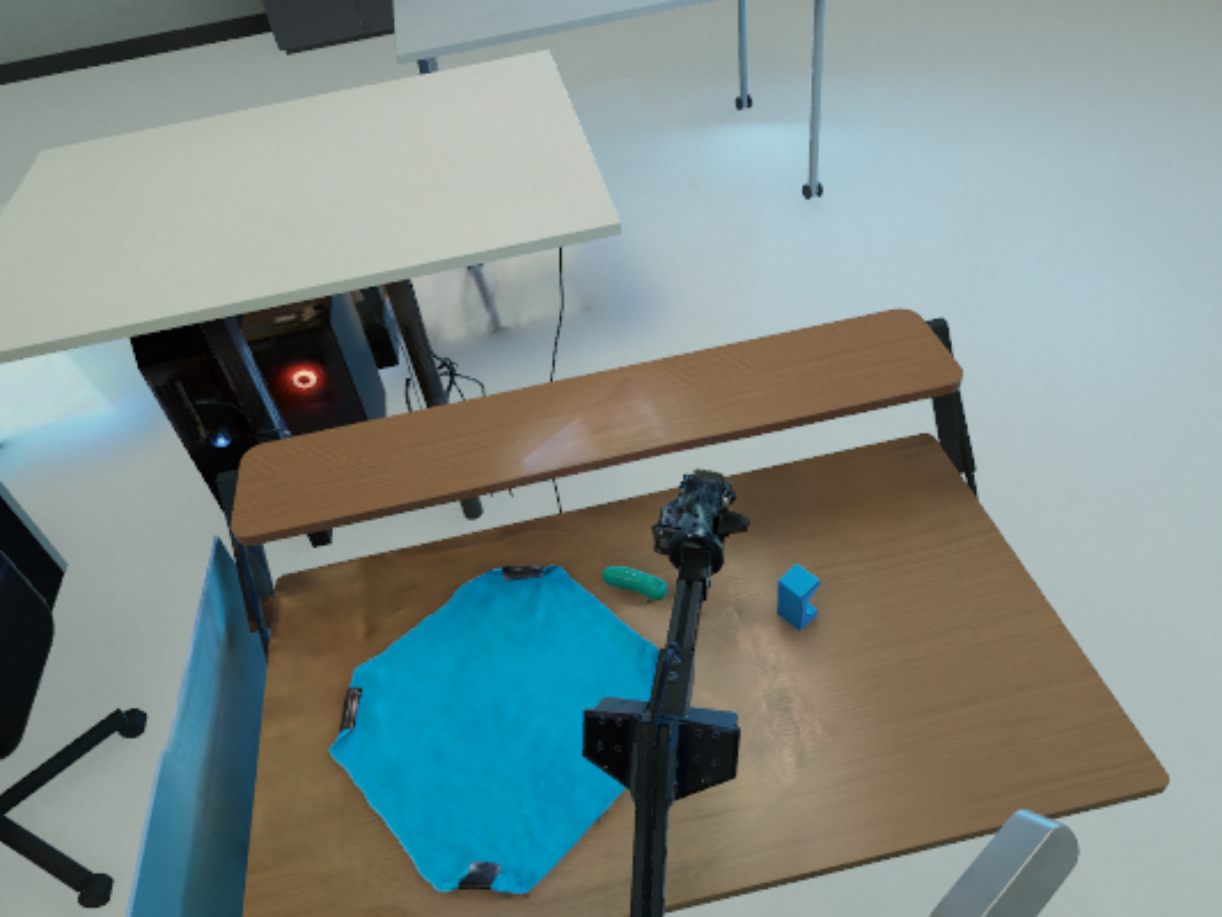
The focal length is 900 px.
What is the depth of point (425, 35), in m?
2.41
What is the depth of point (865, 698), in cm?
87.1
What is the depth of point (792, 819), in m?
0.80
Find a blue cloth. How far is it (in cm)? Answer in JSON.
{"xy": [500, 805], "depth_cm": 83.8}
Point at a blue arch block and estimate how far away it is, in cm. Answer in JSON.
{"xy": [794, 592], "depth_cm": 90.0}
